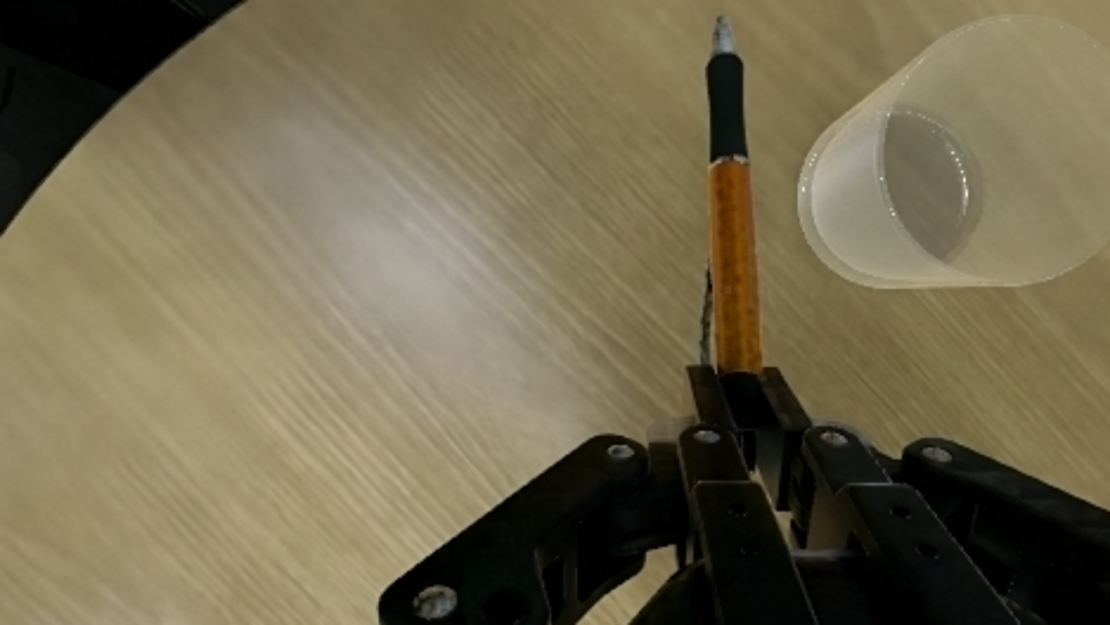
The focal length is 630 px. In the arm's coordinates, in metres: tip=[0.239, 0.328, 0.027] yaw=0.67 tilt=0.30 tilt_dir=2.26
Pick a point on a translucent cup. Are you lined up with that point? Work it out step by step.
Translucent cup: at (988, 124)
Where the gripper would land: (682, 359)
Gap right in the image ≈ 0.115 m
Gap up in the image ≈ 0.098 m
Image right, in the arm's axes = (cos(yaw), sin(yaw)) = (cos(0.67), sin(0.67)) = (0.784, 0.621)
Image up, in the arm's axes = (-sin(yaw), cos(yaw)) = (-0.621, 0.784)
Move = gap right × image right + gap up × image up = 0.115 × (0.784, 0.621) + 0.098 × (-0.621, 0.784) = (0.029, 0.148) m
New position = tip + move = (0.239, 0.328) + (0.029, 0.148) = (0.268, 0.476) m
Length of the move = √(0.029² + 0.148²) = 0.151 m
Lined up (within 0.02 m)? 0.151 ≥ 0.02, so no
